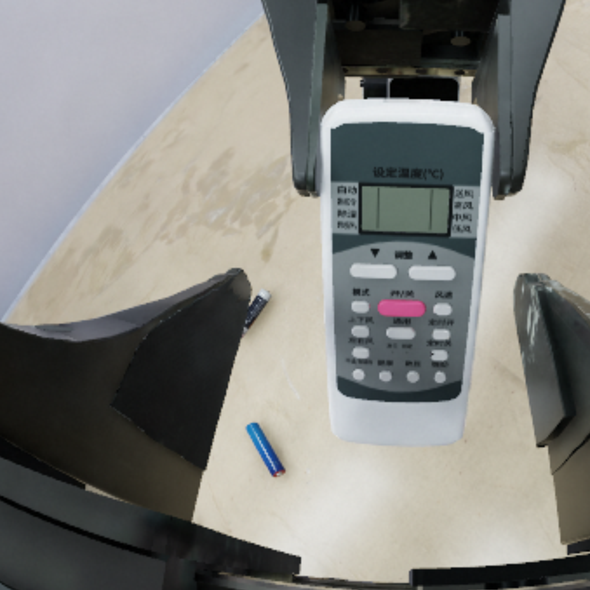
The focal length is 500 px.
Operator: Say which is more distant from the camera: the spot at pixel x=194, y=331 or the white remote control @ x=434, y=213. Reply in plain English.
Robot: Of the spot at pixel x=194, y=331 and the white remote control @ x=434, y=213, the more remote from the camera is the white remote control @ x=434, y=213.
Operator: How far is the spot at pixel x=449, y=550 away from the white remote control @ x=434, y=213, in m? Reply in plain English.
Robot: A straight line from the spot at pixel x=449, y=550 to the white remote control @ x=434, y=213 would be 0.215 m long.
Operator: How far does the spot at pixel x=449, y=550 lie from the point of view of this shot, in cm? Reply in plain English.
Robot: The camera is separated from the spot at pixel x=449, y=550 by 25.8 cm.
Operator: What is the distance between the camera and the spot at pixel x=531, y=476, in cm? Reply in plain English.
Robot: The depth of the spot at pixel x=531, y=476 is 25.0 cm.
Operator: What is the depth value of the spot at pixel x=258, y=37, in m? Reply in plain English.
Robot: In this image, the depth of the spot at pixel x=258, y=37 is roughly 0.614 m.
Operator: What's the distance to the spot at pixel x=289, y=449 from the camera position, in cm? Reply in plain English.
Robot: The distance from the camera to the spot at pixel x=289, y=449 is 34.1 cm.
